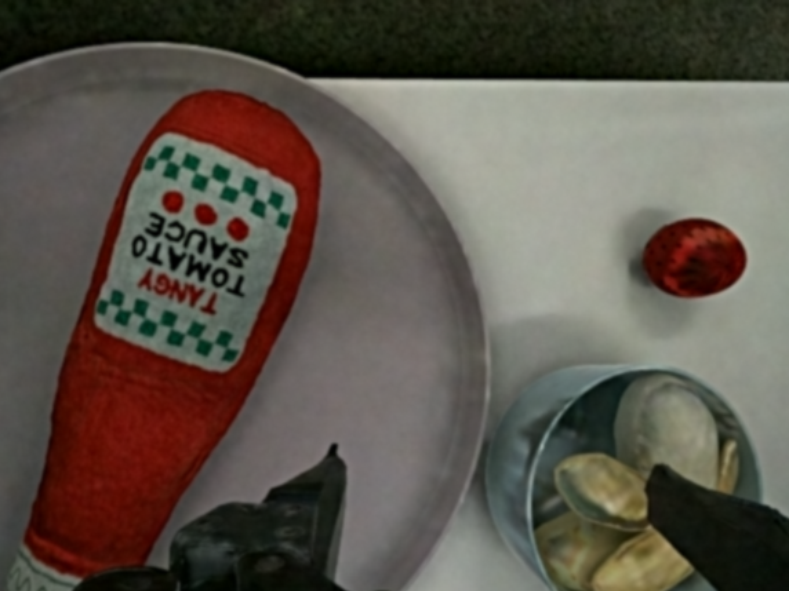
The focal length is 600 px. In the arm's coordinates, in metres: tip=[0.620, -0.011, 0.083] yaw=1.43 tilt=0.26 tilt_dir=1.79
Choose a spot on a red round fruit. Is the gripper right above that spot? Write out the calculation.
Red round fruit: pixel (691, 252)
Spot straight below the gripper: (405, 421)
Gap right in the picture: about 0.129 m
Gap up in the picture: about 0.082 m
Picture right, in the arm's axes = (cos(yaw), sin(yaw)) = (cos(1.43), sin(1.43)) = (0.140, 0.990)
Picture up, in the arm's axes = (-sin(yaw), cos(yaw)) = (-0.990, 0.140)
Move = gap right * picture right + gap up * picture up = 0.129 * (0.140, 0.990) + 0.082 * (-0.990, 0.140) = (-0.063, 0.139) m
New position = tip + move = (0.620, -0.011) + (-0.063, 0.139) = (0.557, 0.128) m
Distance to move = sqrt((-0.063)^2 + 0.139^2) = 0.153 m
Lined up (within 0.02 m)? 0.153 >= 0.02, so no
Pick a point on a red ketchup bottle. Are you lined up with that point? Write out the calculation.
Red ketchup bottle: pixel (142, 342)
Spot straight below the gripper: (405, 421)
Gap right in the picture: about -0.107 m
Gap up in the picture: about 0.036 m
Picture right, in the arm's axes = (cos(yaw), sin(yaw)) = (cos(1.43), sin(1.43)) = (0.140, 0.990)
Picture up, in the arm's axes = (-sin(yaw), cos(yaw)) = (-0.990, 0.140)
Move = gap right * picture right + gap up * picture up = -0.107 * (0.140, 0.990) + 0.036 * (-0.990, 0.140) = (-0.051, -0.101) m
New position = tip + move = (0.620, -0.011) + (-0.051, -0.101) = (0.569, -0.112) m
Distance to move = sqrt((-0.051)^2 + (-0.101)^2) = 0.113 m
Lined up (within 0.02 m)? 0.113 >= 0.02, so no
